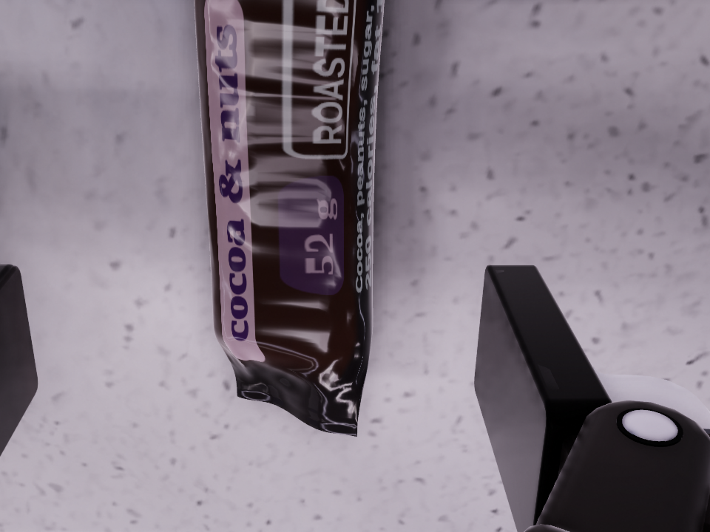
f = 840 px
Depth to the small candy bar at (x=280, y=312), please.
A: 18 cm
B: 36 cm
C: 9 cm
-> A
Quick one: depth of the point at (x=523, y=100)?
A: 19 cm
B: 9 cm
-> A
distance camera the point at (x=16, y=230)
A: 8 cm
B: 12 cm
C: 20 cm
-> C
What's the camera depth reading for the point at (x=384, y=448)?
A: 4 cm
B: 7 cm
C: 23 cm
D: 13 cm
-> C
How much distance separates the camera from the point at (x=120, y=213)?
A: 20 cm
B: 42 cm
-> A
